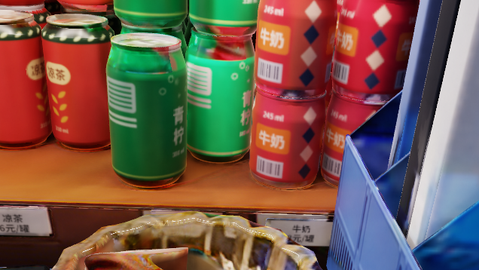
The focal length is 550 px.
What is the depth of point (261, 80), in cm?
45.8
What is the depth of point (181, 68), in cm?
44.3
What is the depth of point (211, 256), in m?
0.432
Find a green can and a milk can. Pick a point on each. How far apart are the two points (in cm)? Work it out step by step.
Green can: at (138, 161), depth ≈ 45.8 cm
Milk can: at (279, 131), depth ≈ 46.5 cm
Gap across the image ≈ 12.1 cm
Depth gap = 46.5 − 45.8 = 0.7 cm
Total distance = √(gap across the image² + depth gap²) = √(12.1² + 0.7²) = 12.1 cm
